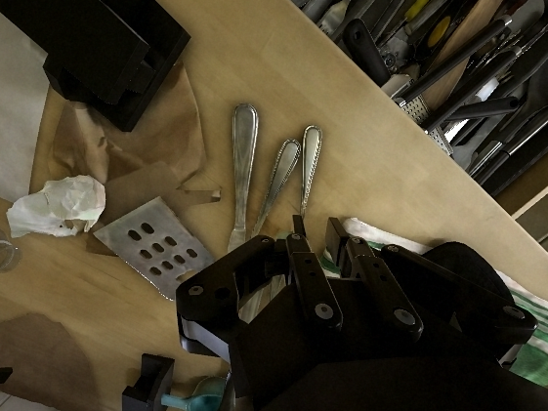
- Pick the farther one: the wooden spatula at (492,0) or pixel (415,320).
(A) pixel (415,320)
(B) the wooden spatula at (492,0)
- B
- Find out if the black angular block at (154,369) is farther than 18 cm from the camera
(A) Yes
(B) No
- A
- depth from camera for pixel (346,226)
(A) 21.5 cm
(B) 36.2 cm
(C) 12.8 cm
- A
- How far does pixel (148,290) lie from the point of view of this shot?
(A) 58.0 cm
(B) 26.5 cm
- B
- does pixel (518,183) sit closer to the lens than pixel (293,213) does
(A) No
(B) Yes
- A
- What's the camera depth reading for pixel (18,293)?
(A) 27.1 cm
(B) 114.4 cm
(C) 55.7 cm
(D) 235.0 cm
- A
